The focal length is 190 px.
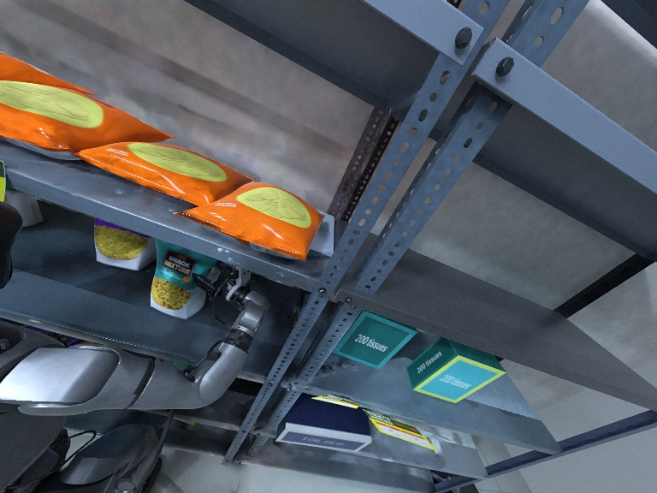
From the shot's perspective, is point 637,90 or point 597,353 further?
point 597,353

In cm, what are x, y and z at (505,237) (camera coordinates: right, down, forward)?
(69.9, -3.6, 75.2)

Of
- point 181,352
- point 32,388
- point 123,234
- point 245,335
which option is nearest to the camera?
point 32,388

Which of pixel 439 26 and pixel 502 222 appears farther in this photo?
pixel 502 222

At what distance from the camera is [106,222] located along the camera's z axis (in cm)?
56.1

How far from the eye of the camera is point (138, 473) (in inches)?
24.11

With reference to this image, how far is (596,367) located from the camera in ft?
1.848

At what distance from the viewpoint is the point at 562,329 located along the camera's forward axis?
722 mm

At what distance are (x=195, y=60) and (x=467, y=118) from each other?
0.705 metres

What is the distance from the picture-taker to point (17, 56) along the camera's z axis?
531 millimetres

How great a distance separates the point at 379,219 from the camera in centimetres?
73.1

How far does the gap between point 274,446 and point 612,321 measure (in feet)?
5.975

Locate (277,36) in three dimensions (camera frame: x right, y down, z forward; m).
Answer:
(-0.124, -0.513, 0.464)

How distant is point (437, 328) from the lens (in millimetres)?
415

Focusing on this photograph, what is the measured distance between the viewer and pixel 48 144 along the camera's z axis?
0.301 m

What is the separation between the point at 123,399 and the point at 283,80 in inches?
30.04

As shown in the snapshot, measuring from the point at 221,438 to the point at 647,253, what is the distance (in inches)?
77.25

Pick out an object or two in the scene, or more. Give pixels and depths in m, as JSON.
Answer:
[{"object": "orange chips bag", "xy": [240, 221], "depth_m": 0.322}, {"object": "grey steel rack", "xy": [399, 170], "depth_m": 0.262}]
